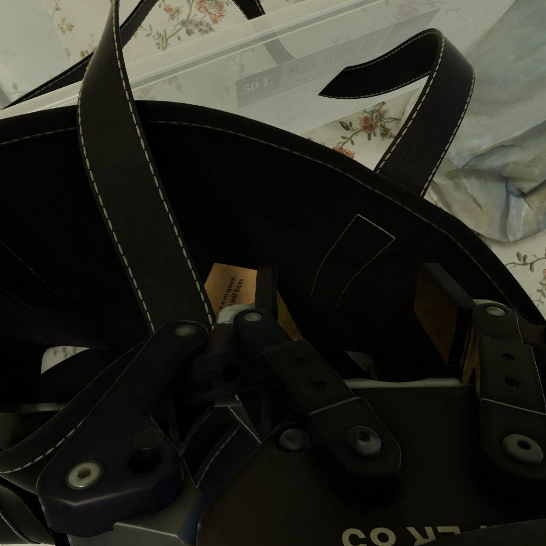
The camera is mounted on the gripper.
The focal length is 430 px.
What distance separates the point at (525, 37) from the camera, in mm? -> about 322 mm
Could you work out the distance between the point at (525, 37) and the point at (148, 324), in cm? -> about 33.8 cm
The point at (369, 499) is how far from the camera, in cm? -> about 7.1 cm
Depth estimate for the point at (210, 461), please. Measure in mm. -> about 266 mm
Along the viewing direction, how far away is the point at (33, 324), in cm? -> about 35.8 cm
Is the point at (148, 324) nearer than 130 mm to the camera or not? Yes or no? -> no
